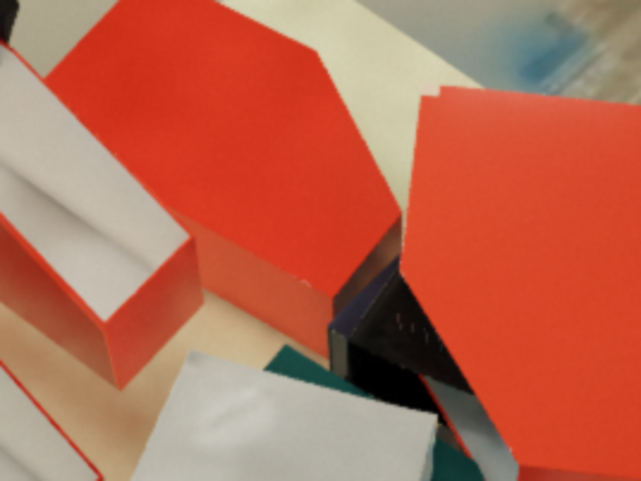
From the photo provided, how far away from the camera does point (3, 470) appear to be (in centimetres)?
207.4

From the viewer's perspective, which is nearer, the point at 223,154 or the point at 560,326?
the point at 560,326

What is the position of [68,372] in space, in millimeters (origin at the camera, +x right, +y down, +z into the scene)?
(-249, 130, 2140)

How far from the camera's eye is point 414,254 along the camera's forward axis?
1.927 metres

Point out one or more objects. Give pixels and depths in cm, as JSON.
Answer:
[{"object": "red file box", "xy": [87, 214], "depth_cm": 202.0}]

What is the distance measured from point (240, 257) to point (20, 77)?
32.3 cm

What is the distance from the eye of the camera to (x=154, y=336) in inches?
76.28

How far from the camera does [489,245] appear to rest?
1.932 metres

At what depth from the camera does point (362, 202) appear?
210.6 cm

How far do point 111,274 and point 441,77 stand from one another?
1.681 ft

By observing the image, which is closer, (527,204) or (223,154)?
(527,204)

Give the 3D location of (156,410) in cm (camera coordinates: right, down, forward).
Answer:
(-15.9, 16.5, 211.3)

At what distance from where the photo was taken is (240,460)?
1809 millimetres

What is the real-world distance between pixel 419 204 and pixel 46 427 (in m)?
0.390

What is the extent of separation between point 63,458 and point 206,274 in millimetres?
280

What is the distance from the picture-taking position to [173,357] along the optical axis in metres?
2.147

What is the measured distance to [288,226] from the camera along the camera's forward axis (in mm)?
2091
